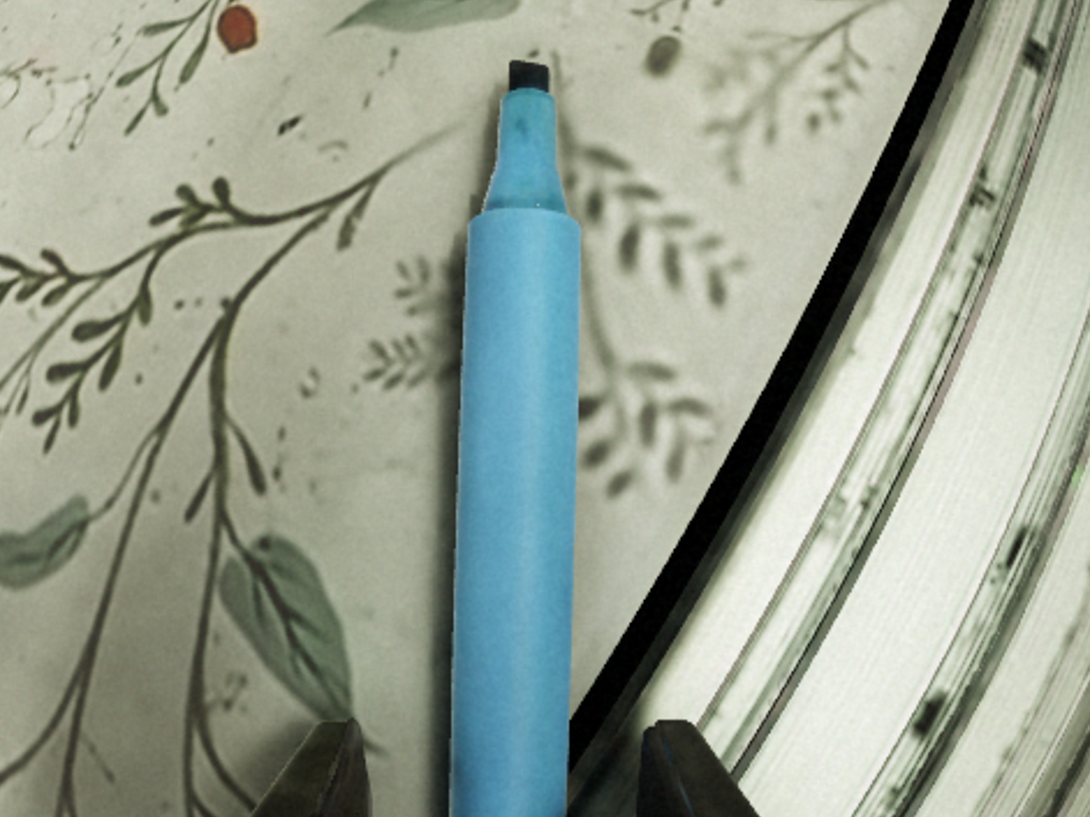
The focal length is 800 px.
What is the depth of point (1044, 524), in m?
0.114
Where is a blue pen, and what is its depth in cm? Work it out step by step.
Position in the image: (538, 376)
Opposite edges: (456, 506), (576, 510)
Size in pixels = sqrt((576 - 456)^2 + (510 - 506)^2) = 120 px
Actual size ≈ 1.5 cm
Depth = focal length * actual size / size in pixels = 800 * 1.5 / 120 = 10.0 cm
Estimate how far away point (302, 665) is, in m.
0.107
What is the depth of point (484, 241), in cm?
9.9
